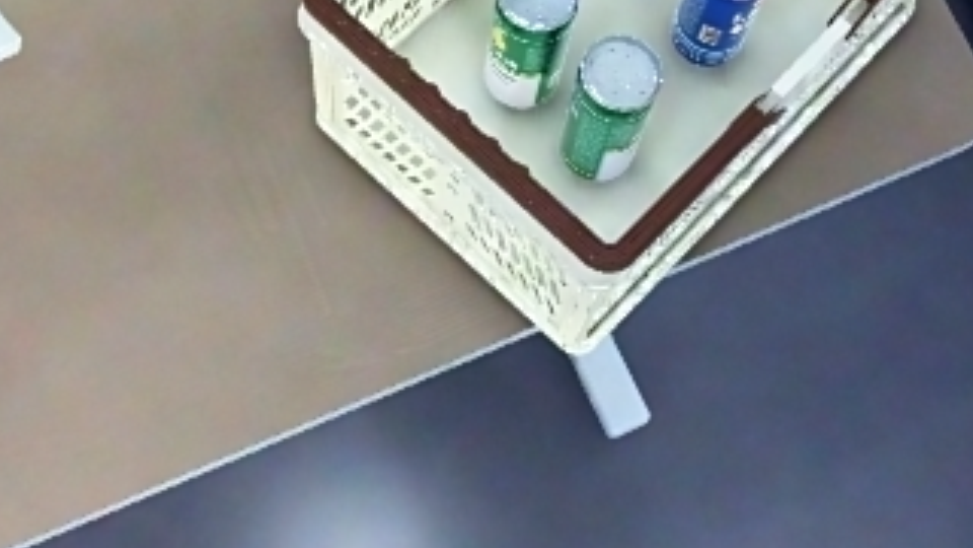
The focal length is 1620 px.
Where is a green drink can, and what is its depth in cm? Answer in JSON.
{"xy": [539, 50], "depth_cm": 104.9}
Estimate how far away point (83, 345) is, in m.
1.044
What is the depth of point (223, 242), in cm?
108.3
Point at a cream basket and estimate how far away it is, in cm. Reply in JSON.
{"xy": [661, 202], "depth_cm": 92.0}
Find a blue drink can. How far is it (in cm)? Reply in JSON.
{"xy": [706, 35], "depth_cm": 112.7}
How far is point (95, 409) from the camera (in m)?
1.031
